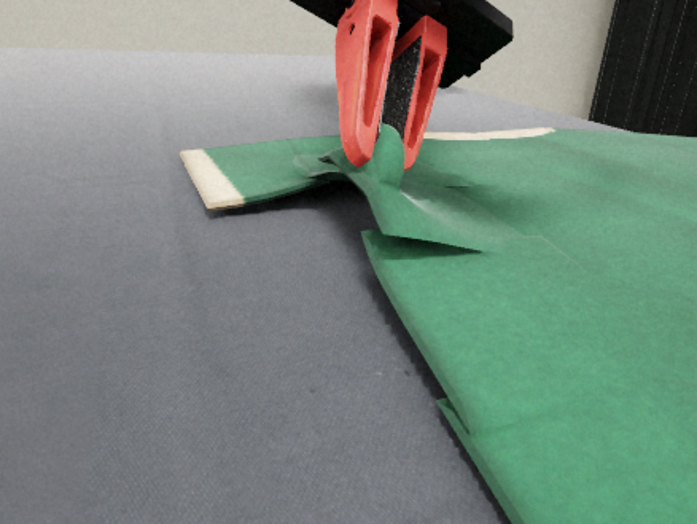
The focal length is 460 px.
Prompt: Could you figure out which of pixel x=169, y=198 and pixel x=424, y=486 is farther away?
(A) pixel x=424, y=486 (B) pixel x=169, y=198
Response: B

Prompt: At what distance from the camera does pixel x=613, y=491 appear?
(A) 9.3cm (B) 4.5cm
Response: A

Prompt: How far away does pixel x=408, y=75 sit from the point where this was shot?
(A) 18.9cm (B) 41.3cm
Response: A

